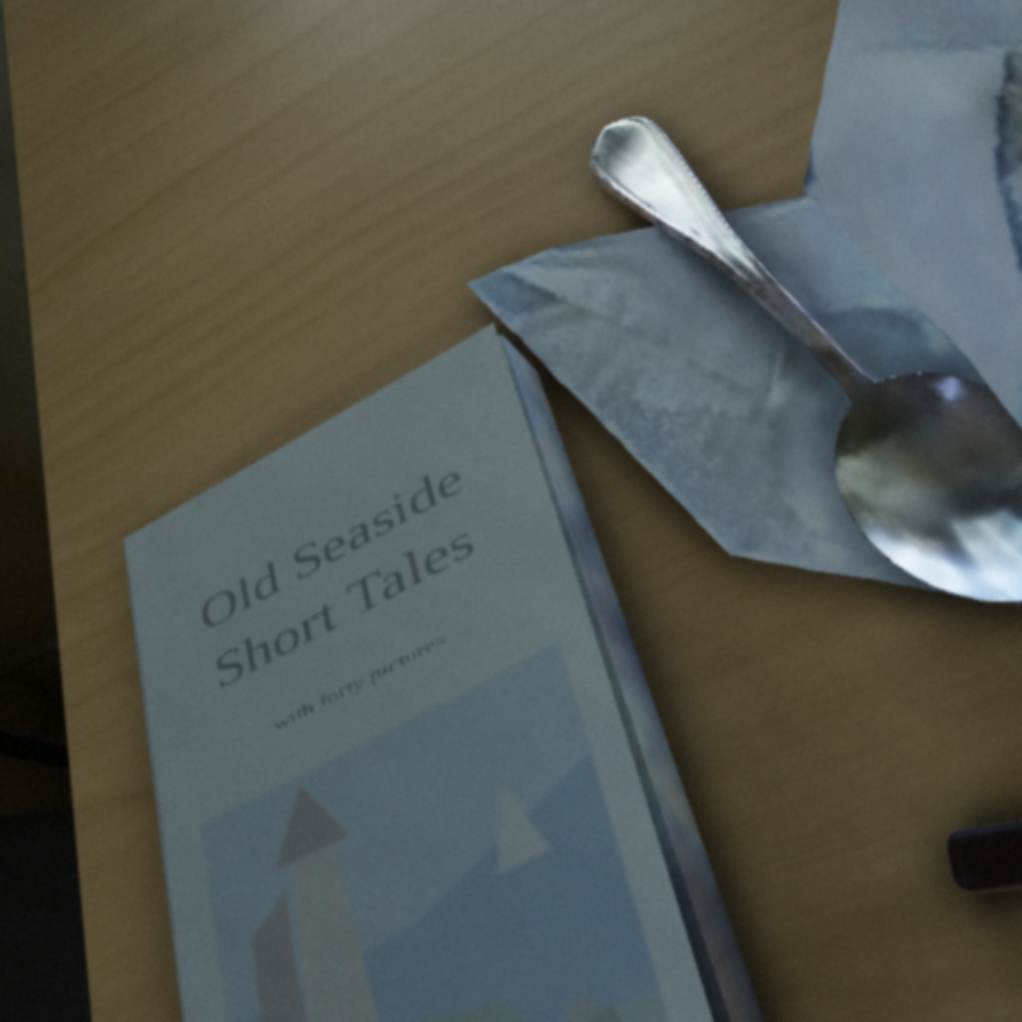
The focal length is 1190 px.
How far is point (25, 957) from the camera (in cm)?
64.6
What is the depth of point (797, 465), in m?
0.291
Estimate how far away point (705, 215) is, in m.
0.322
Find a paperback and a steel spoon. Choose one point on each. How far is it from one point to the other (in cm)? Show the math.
Paperback: at (478, 824), depth ≈ 26.3 cm
Steel spoon: at (934, 515), depth ≈ 27.2 cm
Difference across the image ≈ 12.3 cm
Depth difference = 27.2 - 26.3 = 0.9 cm
Total distance = √(difference across the image² + depth difference²) = √(12.3² + 0.9²) = 12.3 cm
